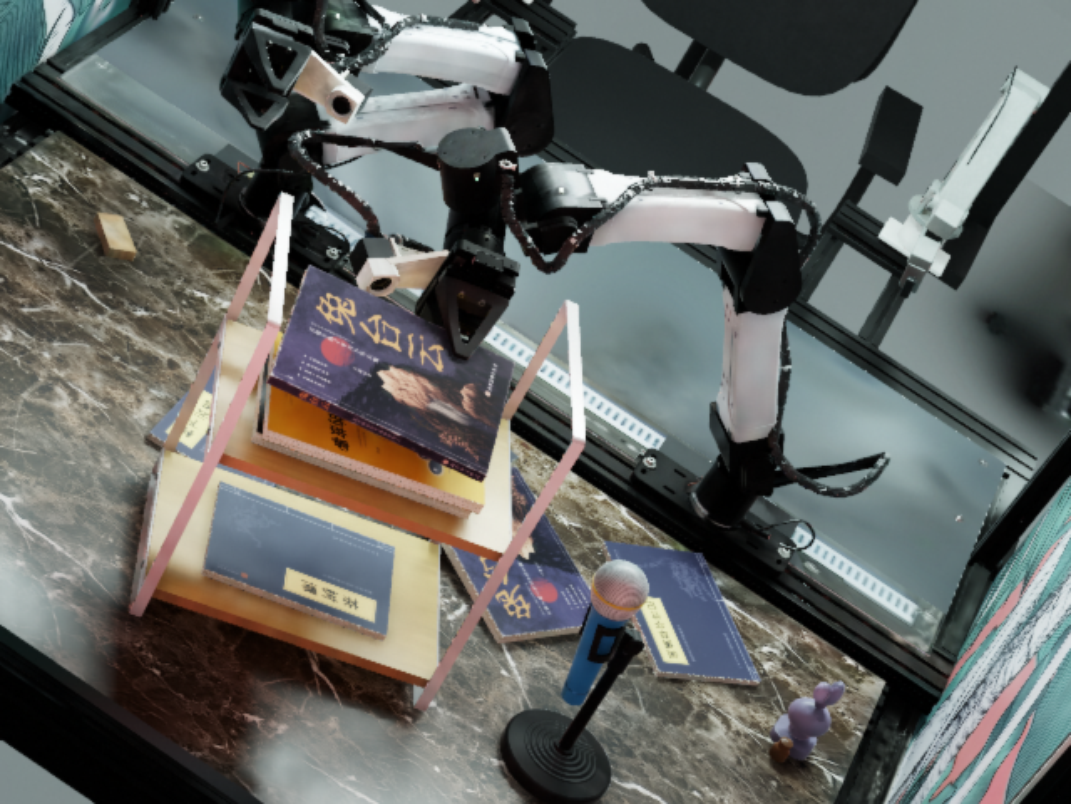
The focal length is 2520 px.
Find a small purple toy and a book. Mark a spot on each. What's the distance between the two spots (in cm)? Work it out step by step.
Small purple toy: pixel (795, 722), depth ≈ 256.4 cm
Book: pixel (365, 376), depth ≈ 222.3 cm
Difference across the image ≈ 54.1 cm
Depth difference = 256.4 − 222.3 = 34.1 cm
Distance = √(difference across the image² + depth difference²) = √(54.1² + 34.1²) = 64.0 cm
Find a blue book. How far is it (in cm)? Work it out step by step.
Location: (280, 568)
Opposite edges: (209, 527), (391, 594)
Size in pixels = √((391 − 209)² + (594 − 527)²) = 194 px
Actual size ≈ 18.6 cm
Distance from the camera = focal length × actual size ÷ size in pixels = 2520 × 18.6 ÷ 194 = 241.6 cm
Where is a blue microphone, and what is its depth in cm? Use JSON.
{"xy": [631, 585], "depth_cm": 223.0}
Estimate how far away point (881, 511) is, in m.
2.99
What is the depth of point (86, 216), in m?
2.71
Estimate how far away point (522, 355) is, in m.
2.89
